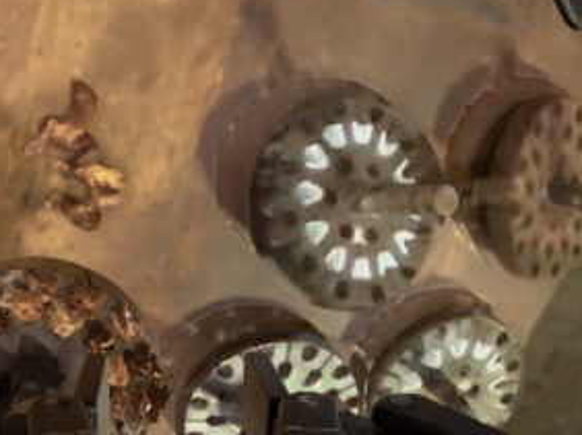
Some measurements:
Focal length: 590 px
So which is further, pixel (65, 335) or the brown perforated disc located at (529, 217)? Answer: The brown perforated disc located at (529, 217), by depth.
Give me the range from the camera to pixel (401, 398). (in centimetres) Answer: Somewhere near 11.4 centimetres.
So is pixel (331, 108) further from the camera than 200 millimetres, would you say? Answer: yep
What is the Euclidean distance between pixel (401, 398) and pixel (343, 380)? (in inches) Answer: It comes to 13.7 inches.
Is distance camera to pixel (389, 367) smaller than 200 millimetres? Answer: nope
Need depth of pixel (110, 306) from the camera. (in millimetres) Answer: Estimated at 250 millimetres.
